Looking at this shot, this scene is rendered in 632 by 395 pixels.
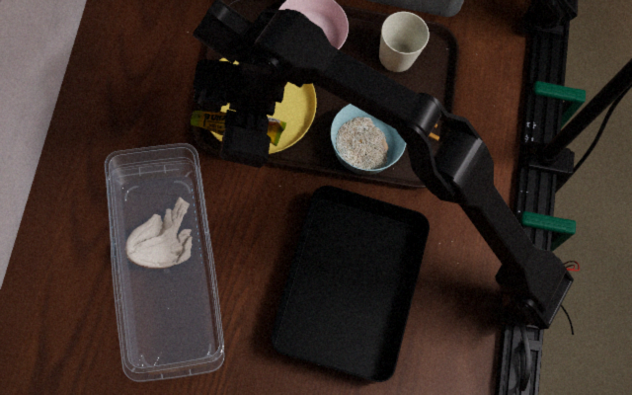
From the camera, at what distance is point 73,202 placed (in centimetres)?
137.8

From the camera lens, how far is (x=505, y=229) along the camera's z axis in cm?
116.0

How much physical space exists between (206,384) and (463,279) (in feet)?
1.378

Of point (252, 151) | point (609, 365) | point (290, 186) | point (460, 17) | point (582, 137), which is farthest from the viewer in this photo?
point (582, 137)

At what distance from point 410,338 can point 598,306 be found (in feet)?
3.298

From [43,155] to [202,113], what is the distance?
0.297 metres

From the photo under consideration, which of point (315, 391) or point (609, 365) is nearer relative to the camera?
point (315, 391)

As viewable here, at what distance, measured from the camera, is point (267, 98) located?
3.839 ft

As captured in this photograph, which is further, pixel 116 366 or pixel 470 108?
pixel 470 108

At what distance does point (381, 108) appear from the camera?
1039 mm

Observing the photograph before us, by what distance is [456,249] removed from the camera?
1.414 meters

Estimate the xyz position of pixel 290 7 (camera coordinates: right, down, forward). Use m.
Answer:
(-0.041, -0.312, 1.488)

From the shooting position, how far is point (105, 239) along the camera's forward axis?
1.364 metres

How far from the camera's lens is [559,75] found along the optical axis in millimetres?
1519

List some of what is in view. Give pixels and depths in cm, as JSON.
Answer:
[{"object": "light blue bowl", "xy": [349, 113], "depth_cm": 143.6}, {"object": "clear plastic bin", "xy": [154, 320], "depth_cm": 132.3}, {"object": "white cup", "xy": [411, 33], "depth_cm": 148.1}, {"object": "black tray", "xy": [345, 287], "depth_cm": 137.2}, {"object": "crumpled white tissue", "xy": [146, 248], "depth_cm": 132.6}]

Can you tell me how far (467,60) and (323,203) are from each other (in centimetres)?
35.9

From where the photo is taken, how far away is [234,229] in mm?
1389

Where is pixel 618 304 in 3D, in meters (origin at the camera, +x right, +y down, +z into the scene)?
(0.737, 0.261, 2.210)
